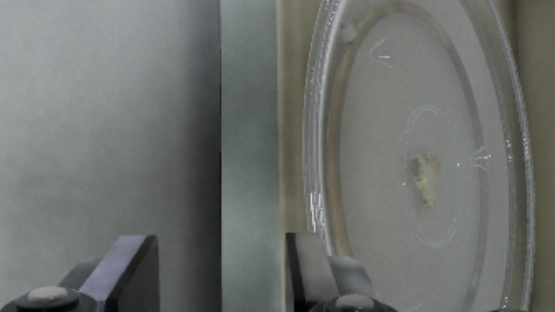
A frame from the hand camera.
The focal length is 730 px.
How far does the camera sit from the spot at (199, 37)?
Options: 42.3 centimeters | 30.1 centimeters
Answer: 30.1 centimeters
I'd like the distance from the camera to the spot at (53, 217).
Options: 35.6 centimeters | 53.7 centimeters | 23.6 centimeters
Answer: 23.6 centimeters
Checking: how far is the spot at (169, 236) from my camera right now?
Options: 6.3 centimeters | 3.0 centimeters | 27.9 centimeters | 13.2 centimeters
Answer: 27.9 centimeters
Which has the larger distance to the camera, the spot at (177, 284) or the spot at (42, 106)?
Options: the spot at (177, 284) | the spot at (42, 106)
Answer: the spot at (177, 284)
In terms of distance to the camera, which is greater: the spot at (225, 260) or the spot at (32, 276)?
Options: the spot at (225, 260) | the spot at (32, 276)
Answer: the spot at (225, 260)
